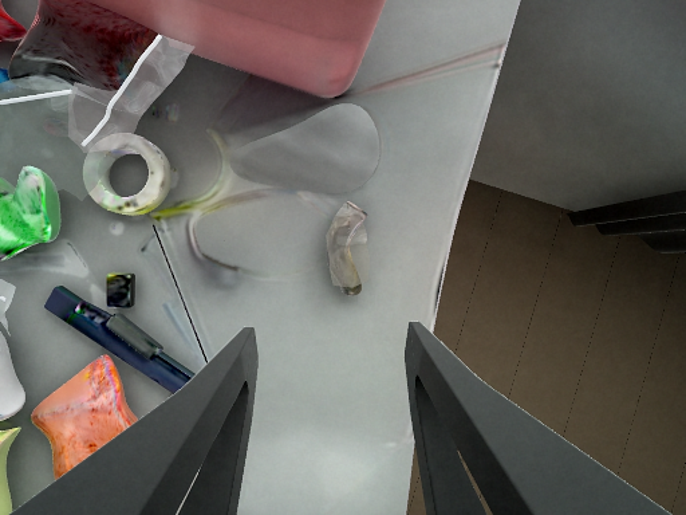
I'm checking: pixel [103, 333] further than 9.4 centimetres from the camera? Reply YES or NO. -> YES.
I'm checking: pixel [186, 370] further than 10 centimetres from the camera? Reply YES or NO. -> YES.
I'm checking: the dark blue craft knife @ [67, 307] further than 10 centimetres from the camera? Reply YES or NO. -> YES.
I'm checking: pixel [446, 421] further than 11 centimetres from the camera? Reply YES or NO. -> NO.
